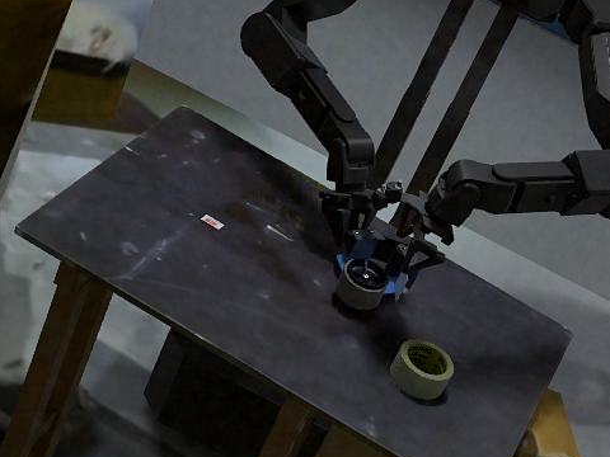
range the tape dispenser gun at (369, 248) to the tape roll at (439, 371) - 0.3 m
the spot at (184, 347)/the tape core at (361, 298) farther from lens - The spot at (184, 347)
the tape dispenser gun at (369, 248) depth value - 2.5 m
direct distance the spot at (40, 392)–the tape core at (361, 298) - 0.6 m
